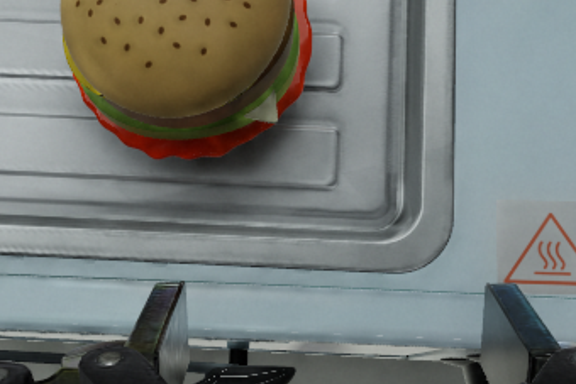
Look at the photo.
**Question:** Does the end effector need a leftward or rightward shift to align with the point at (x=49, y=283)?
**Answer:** left

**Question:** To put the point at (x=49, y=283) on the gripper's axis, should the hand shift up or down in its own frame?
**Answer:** down

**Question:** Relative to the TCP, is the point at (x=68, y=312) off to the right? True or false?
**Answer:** False.

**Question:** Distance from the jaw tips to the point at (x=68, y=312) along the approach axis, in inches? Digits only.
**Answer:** 2.0

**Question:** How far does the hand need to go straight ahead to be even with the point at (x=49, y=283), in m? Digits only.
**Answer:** 0.055

